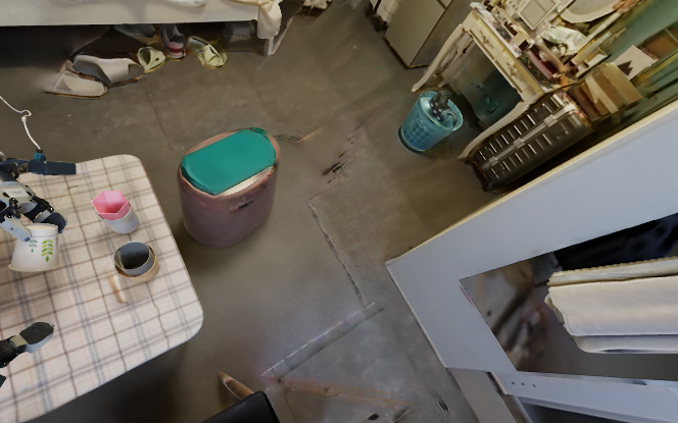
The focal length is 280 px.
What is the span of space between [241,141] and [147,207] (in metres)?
0.415

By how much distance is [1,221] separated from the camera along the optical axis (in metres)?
0.510

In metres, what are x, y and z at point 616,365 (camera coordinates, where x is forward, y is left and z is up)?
(0.818, -0.787, -0.437)

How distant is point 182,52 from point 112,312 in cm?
162.4

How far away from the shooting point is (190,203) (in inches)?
40.35

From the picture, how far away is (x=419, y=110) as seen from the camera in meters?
1.884

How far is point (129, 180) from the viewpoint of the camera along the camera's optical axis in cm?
85.0

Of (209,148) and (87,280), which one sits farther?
(209,148)

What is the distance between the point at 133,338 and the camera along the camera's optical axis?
2.290 ft

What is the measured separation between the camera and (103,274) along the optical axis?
2.401ft

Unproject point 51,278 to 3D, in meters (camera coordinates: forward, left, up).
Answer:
(0.692, 0.719, -0.166)

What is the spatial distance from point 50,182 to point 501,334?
1581 millimetres

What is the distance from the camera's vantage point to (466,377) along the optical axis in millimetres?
1381

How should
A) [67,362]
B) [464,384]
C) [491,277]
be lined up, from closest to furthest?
[67,362] < [491,277] < [464,384]

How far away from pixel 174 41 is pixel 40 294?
160.4cm

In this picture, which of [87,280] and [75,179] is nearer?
[87,280]

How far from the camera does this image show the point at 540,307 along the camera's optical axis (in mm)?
941
